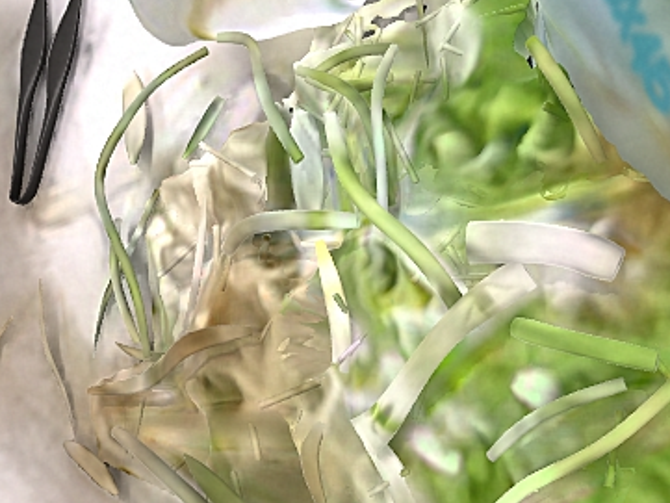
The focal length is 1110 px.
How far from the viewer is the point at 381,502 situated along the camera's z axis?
38.0 centimetres

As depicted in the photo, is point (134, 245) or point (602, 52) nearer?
point (602, 52)

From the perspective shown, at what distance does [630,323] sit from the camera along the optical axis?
0.34 m

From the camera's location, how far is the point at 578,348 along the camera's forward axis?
1.056ft

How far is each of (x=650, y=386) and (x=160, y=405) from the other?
0.21 metres

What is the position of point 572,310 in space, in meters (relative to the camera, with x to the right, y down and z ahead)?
(0.073, 0.018, 0.349)

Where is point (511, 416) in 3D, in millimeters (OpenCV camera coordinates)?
(56, 52, 358)

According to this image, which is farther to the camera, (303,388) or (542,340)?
(303,388)

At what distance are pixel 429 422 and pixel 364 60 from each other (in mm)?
140

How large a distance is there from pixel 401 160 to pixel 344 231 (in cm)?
4.2

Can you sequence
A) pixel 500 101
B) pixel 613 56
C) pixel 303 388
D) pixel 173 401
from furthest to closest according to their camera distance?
pixel 173 401
pixel 303 388
pixel 500 101
pixel 613 56

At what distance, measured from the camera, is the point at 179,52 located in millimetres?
488

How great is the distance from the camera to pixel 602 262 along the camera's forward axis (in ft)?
1.07

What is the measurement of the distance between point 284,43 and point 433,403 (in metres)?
0.18

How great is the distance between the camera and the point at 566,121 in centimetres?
36.3

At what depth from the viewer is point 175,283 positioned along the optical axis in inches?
18.35

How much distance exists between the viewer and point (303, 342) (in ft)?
1.37
